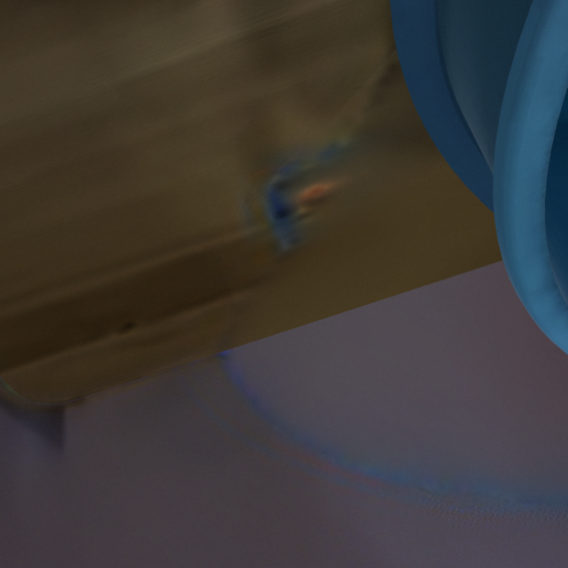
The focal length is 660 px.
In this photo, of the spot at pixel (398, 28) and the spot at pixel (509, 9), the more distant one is the spot at pixel (398, 28).
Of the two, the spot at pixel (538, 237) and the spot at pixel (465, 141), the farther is the spot at pixel (465, 141).
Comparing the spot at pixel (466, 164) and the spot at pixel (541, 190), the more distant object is the spot at pixel (466, 164).
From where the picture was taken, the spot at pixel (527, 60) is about 11.8 centimeters away.
